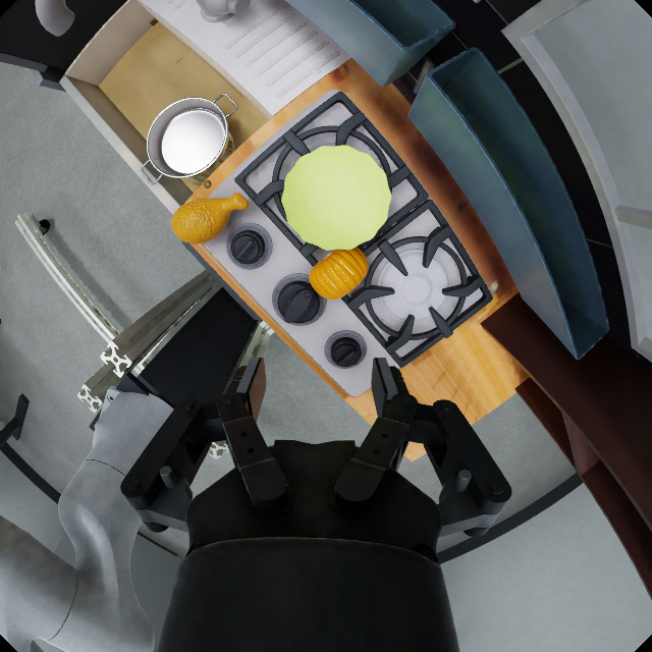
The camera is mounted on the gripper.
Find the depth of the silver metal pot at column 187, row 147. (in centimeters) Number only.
32.6
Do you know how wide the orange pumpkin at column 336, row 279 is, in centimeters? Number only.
4.4
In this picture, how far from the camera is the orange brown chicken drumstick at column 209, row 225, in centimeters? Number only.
27.9
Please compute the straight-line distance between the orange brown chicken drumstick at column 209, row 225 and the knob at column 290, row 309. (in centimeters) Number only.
12.4
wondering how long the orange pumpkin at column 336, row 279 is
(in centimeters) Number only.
6.3
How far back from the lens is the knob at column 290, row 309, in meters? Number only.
0.334
